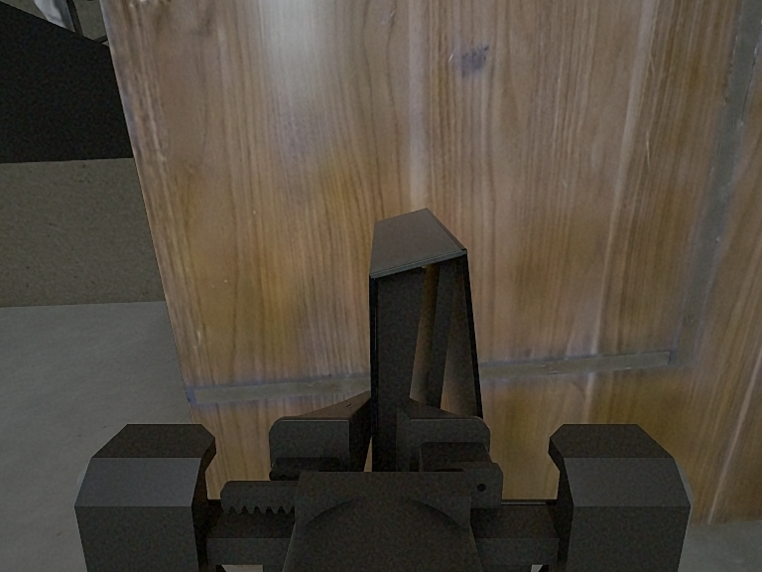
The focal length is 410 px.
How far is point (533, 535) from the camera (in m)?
0.127
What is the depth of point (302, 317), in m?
0.365
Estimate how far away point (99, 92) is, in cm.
51.3
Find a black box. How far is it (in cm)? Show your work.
Location: (404, 262)
Edge pixels: (370, 340), (475, 338)
Size in the image = √((475 − 370)² + (340 − 338)²) = 105 px
Actual size ≈ 4.0 cm
Distance from the camera = focal length × actual size ÷ size in the image = 410 × 4.0 ÷ 105 = 15.6 cm
